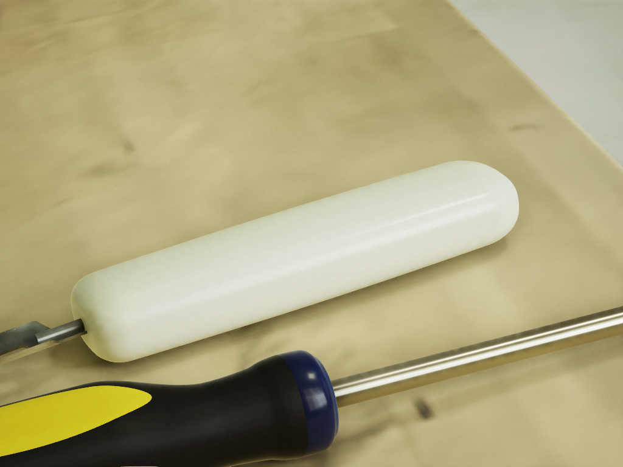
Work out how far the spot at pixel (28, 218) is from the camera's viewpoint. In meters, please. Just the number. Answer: 0.626
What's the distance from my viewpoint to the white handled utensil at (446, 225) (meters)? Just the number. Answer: 0.561
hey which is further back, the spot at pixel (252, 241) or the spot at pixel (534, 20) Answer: spot at pixel (534, 20)
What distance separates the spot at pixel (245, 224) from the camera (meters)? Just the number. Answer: 0.564
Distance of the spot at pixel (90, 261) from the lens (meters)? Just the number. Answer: 0.599
